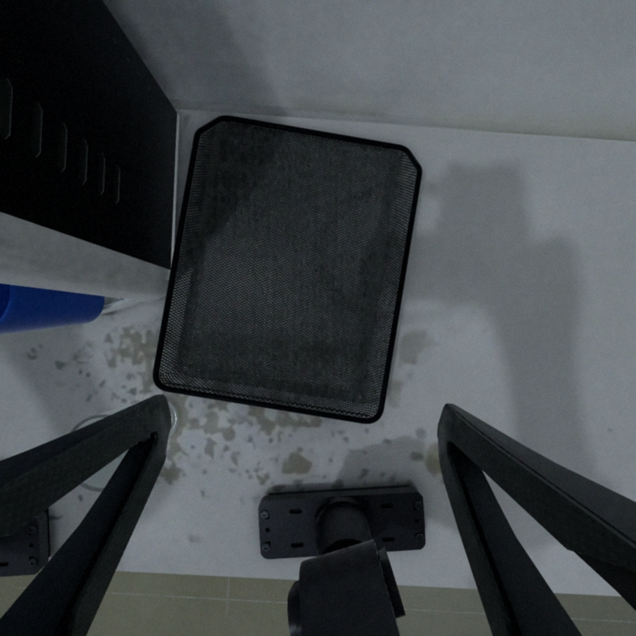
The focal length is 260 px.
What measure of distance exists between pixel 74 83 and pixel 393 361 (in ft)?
1.278

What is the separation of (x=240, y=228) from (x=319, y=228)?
101 mm

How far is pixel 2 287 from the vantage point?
0.260 metres

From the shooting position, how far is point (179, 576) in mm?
1045

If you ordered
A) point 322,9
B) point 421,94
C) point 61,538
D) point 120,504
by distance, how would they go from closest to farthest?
point 120,504
point 322,9
point 421,94
point 61,538

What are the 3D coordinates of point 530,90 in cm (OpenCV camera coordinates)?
(24.1, -25.8, 30.0)

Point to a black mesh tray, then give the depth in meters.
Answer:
(390, 181), 0.340 meters

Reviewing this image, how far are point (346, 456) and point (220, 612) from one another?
128.0 centimetres

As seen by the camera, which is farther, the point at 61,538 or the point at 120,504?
the point at 61,538

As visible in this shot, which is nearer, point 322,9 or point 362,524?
point 322,9

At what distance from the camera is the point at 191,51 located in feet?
0.922

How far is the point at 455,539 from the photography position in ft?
1.118

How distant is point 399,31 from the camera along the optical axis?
0.817 ft

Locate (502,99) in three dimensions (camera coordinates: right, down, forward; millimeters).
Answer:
(219, -259, 315)

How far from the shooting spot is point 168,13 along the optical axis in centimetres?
24.6

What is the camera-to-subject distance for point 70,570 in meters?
0.063

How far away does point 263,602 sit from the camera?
1047 mm

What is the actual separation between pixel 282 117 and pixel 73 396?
17.70 inches
